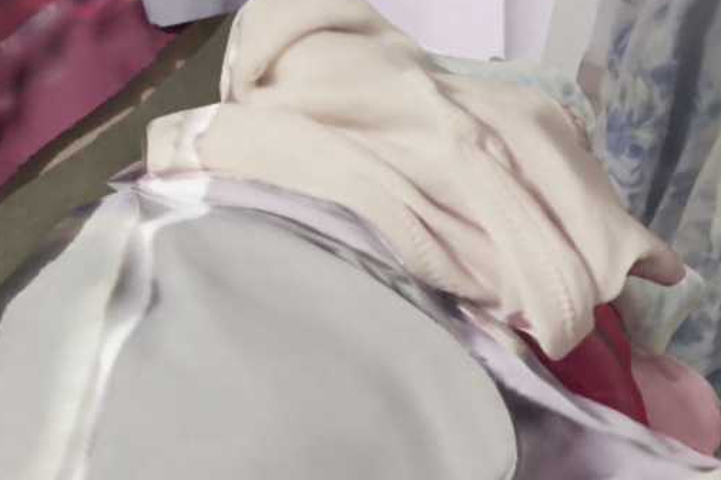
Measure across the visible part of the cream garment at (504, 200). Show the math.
Real size ~ 13.5 cm
Edge pixels: (222, 70), (679, 281)
Apparent size = sqrt((679 - 222)**2 + (281 - 70)**2) = 503 px
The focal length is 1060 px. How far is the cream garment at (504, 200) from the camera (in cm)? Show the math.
Depth = focal length * real size / apparent size = 1060 * 13.5 / 503 = 28.4 cm
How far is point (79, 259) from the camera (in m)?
0.24
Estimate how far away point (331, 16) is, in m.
0.30
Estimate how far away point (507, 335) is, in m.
0.29
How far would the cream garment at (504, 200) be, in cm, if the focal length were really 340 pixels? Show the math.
Depth = focal length * real size / apparent size = 340 * 13.5 / 503 = 9.1 cm
